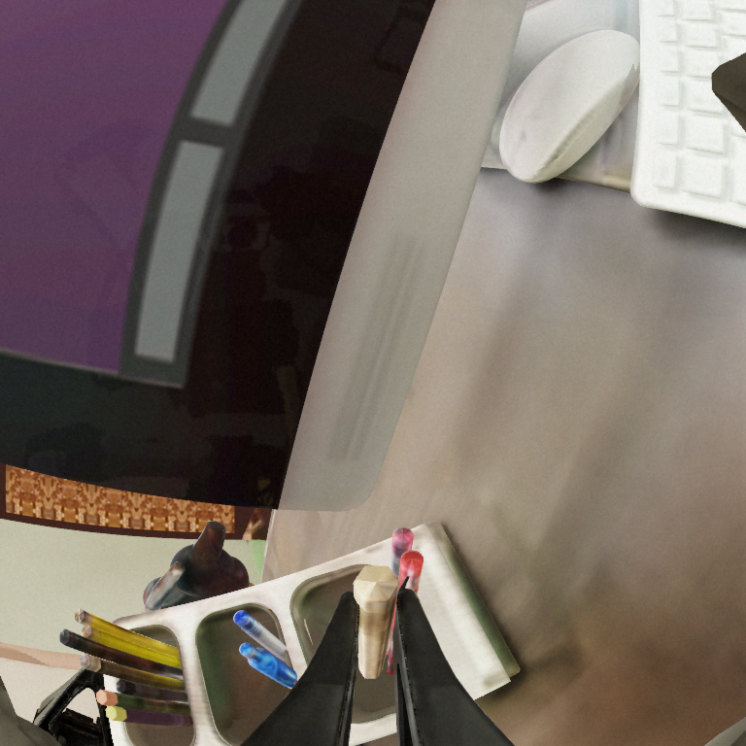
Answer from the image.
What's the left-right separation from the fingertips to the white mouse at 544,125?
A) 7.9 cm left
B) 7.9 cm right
B)
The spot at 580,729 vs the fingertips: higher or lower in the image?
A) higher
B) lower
B)
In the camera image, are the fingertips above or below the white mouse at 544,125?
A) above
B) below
B)
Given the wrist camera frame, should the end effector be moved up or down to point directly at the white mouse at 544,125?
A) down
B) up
B)
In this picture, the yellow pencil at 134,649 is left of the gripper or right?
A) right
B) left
B)
